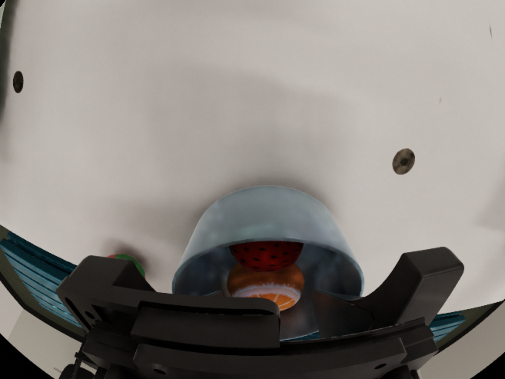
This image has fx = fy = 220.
1. gripper to pixel [27, 268] move?? left right up down fwd back
Give it in cm.
In gripper coordinates, the offset from the fingertips to pixel [27, 268] is 41.0 cm left, 7.3 cm down and 3.7 cm forward.
2. How far away from the fingertips is pixel [95, 168], in cm?
Measured at the fingertips, my distance to pixel [95, 168] is 15.7 cm.
3. Shift the hand to face pixel [430, 162]: how much over and up or down, in cm?
In the wrist camera view, aligning the jaws with pixel [430, 162] takes a move of 11.8 cm right and 9.9 cm up.
